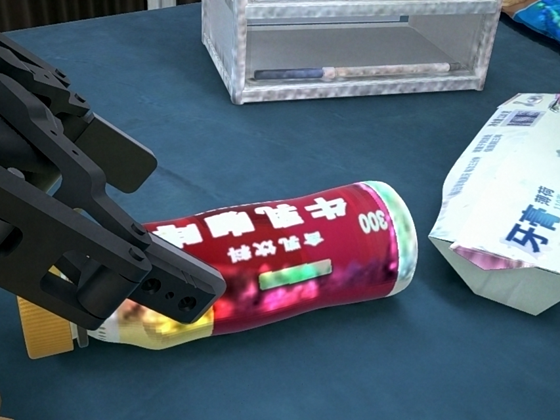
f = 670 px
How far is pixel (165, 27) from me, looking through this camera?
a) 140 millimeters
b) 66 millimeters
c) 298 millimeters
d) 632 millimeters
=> d
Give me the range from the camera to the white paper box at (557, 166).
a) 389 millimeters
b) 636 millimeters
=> a
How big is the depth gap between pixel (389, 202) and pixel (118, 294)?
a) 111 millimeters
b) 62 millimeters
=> a
